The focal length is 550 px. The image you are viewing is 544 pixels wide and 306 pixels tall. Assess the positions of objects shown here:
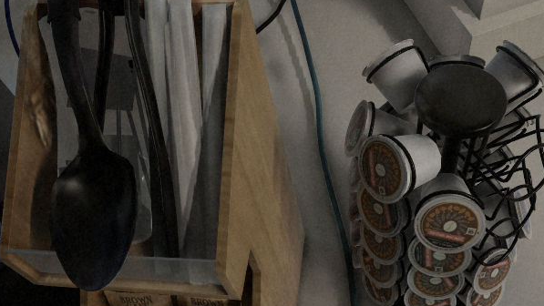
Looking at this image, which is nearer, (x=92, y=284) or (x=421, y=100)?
(x=92, y=284)

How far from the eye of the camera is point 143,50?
1.312ft

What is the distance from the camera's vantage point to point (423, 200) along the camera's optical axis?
39.7 centimetres

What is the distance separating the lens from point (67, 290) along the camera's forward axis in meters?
0.60

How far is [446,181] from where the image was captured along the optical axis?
0.41 meters

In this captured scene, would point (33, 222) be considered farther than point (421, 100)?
Yes

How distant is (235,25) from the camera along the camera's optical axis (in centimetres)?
38.4

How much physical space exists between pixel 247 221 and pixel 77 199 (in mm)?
123

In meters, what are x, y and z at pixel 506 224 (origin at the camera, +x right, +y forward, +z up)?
(0.218, 0.503, -0.067)

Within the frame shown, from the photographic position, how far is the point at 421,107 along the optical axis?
397 mm

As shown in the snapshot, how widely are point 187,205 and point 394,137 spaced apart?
157mm

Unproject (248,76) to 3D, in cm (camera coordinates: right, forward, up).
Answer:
(-1.7, 40.6, 5.6)

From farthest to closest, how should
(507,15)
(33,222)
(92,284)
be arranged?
1. (507,15)
2. (33,222)
3. (92,284)

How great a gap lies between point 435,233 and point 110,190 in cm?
23.8

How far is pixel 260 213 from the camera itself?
1.515 feet

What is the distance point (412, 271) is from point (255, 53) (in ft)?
0.79

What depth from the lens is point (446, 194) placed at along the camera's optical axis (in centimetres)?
38.7

